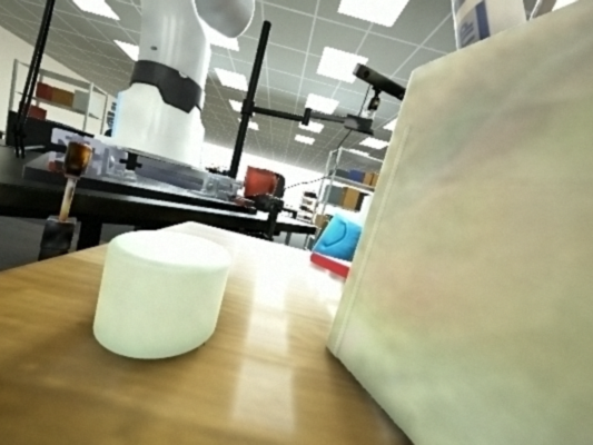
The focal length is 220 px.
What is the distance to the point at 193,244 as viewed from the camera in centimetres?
6.8

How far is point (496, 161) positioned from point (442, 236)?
0.061ft

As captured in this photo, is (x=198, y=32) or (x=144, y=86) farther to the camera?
(x=198, y=32)

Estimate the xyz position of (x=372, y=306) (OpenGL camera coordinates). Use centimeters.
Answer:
(2.1, -2.5, -6.8)

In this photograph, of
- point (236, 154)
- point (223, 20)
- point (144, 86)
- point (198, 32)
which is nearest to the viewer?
point (144, 86)

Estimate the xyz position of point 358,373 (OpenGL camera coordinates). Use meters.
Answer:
(0.017, -0.045, -0.067)

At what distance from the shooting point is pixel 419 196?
6.3 cm

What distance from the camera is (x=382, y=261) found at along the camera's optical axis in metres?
0.068

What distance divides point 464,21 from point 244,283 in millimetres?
128

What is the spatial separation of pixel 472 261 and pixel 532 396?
0.023 metres

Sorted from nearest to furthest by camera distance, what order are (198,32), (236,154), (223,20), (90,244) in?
(198,32), (223,20), (236,154), (90,244)

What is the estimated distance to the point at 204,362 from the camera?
5.6 cm

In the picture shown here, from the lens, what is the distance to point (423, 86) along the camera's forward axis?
0.068 meters

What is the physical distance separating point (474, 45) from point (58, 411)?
11.8 cm

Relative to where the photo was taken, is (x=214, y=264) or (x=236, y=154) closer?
(x=214, y=264)

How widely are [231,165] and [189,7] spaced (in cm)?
41.2

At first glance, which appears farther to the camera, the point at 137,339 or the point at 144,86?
the point at 144,86

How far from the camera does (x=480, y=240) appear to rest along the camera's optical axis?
51 mm

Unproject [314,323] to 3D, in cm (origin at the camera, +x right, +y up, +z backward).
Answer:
(0.6, -4.3, -9.5)

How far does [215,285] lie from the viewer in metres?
0.059

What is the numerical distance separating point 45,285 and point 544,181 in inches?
5.23

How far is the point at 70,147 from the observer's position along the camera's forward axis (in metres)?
0.159

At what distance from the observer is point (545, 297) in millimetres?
42
